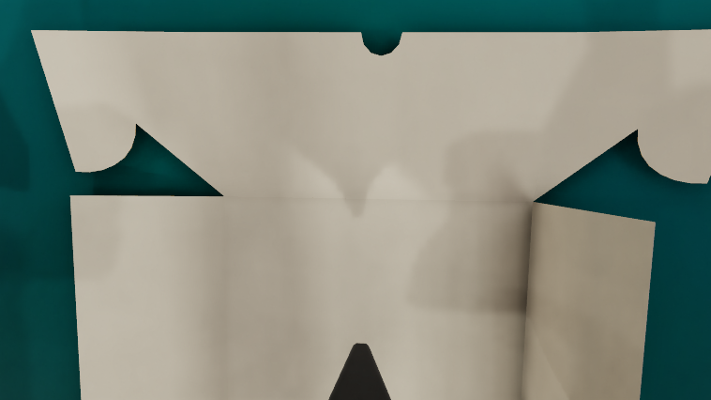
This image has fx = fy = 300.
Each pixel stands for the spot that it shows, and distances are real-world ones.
Please determine how far apart the spot at pixel (606, 74) and the spot at pixel (284, 224) are.
14.3 cm.

Please report the distance between the lens and the spot at pixel (708, 185).
13.3 cm.

Please tell me whether the spot at pixel (606, 74) or the spot at pixel (666, 235) is farther from the camera.
The spot at pixel (666, 235).

The spot at pixel (603, 290) is how far from the camera?
8.7 cm.

